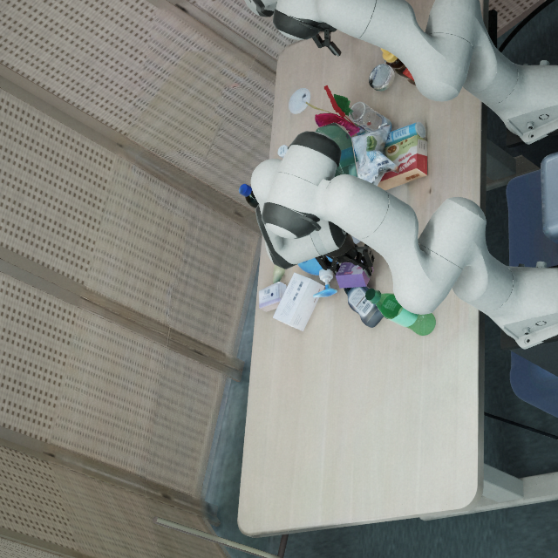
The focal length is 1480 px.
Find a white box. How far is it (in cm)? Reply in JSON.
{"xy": [290, 315], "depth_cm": 364.2}
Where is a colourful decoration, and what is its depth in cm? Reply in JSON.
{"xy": [323, 119], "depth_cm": 366.7}
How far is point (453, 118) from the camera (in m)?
3.584
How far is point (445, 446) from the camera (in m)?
3.266
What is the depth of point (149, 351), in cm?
447.7
